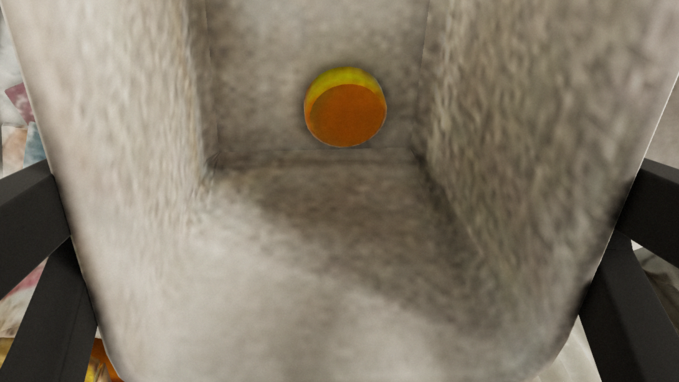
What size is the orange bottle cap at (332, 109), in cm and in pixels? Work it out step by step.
True size ≈ 1.8 cm
Endpoints: (304, 117), (384, 97)
Size in the image = √((384 - 304)² + (117 - 97)²) = 82 px
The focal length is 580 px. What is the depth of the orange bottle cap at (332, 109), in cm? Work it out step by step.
Distance = focal length × true size / size in the image = 580 × 1.8 / 82 = 12.7 cm
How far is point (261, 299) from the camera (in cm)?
11.1
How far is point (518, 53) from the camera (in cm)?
9.3
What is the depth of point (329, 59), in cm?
12.4
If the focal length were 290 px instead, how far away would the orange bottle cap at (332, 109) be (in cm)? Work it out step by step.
Distance = focal length × true size / size in the image = 290 × 1.8 / 82 = 6.4 cm
